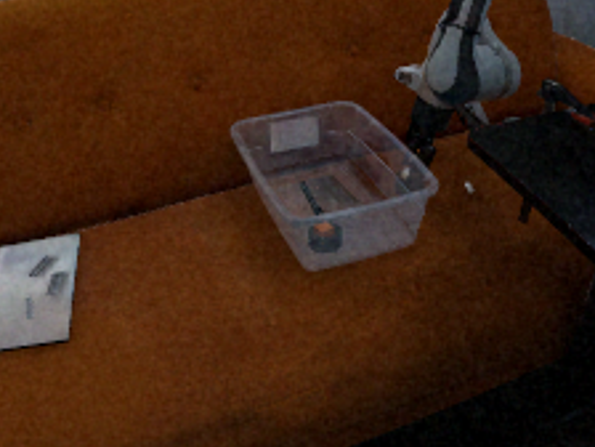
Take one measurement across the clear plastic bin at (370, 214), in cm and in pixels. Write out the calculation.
True span ≈ 27.0 cm
Edges: (268, 209), (403, 146)
Span in the image = sqrt((403 - 268)^2 + (209 - 146)^2) = 149 px
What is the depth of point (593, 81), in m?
1.45
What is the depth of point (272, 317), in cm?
101.9
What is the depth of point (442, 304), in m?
1.06
